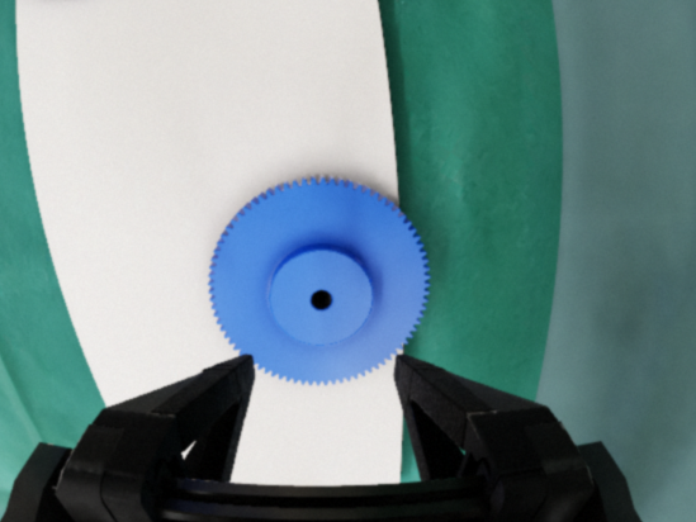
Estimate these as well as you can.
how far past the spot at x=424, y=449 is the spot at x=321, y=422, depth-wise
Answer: 5.2 in
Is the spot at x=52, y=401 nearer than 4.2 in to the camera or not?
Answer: no
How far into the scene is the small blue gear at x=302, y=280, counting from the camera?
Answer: 7.5 in
